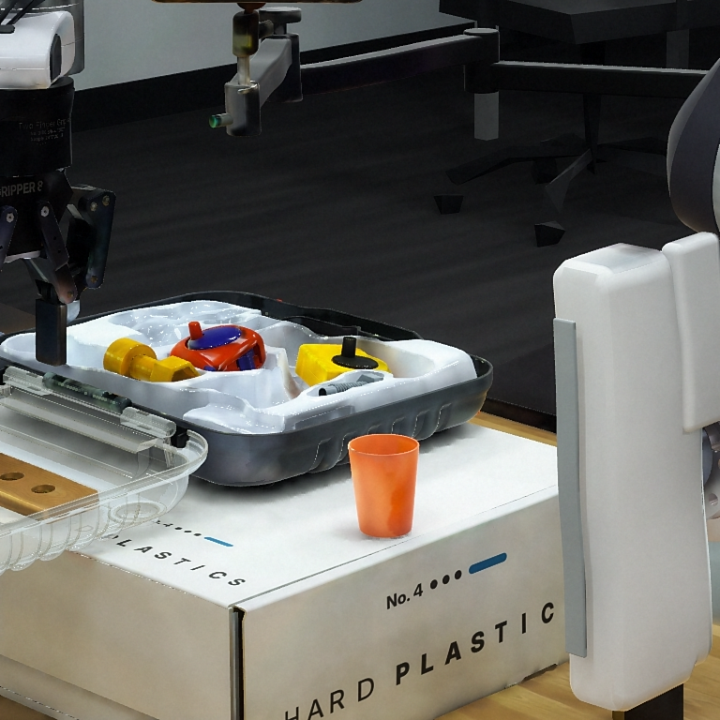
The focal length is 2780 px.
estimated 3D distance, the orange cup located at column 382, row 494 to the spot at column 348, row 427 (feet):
0.3
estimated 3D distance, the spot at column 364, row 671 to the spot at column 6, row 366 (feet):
1.2
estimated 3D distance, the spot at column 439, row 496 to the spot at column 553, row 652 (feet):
0.4
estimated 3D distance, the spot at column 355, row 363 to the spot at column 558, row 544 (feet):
0.6
